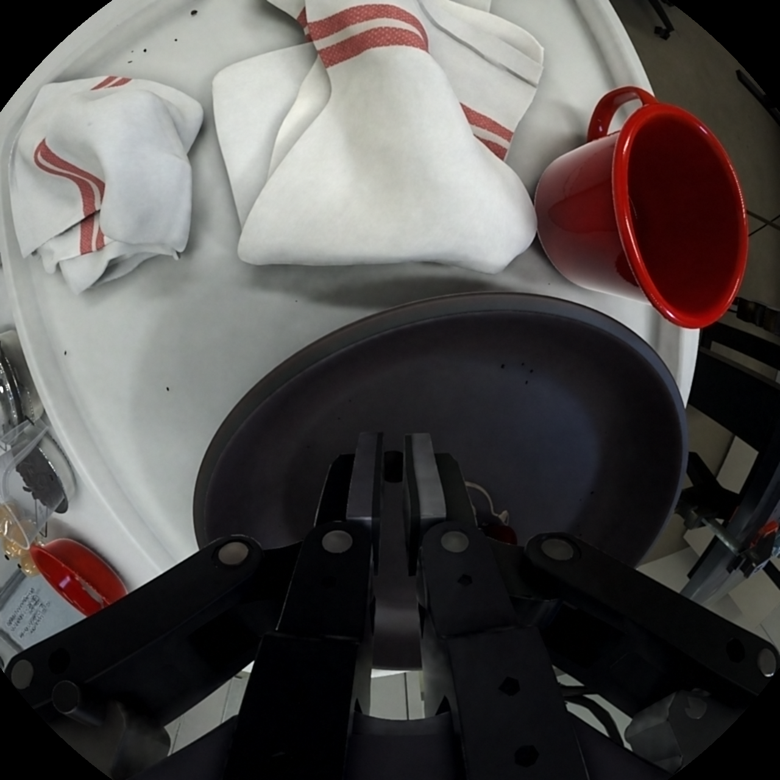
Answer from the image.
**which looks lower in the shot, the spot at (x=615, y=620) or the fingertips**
the spot at (x=615, y=620)

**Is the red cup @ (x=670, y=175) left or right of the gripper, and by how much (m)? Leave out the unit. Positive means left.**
-0.14

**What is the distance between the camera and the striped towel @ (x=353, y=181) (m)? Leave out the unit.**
0.11

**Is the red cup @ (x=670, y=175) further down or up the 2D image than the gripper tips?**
up

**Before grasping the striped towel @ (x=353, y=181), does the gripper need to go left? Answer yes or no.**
yes

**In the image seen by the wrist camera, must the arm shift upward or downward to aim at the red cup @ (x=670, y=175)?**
up

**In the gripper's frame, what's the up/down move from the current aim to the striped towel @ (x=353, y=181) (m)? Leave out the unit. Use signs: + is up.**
0.09

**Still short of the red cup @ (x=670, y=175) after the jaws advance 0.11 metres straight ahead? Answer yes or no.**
no

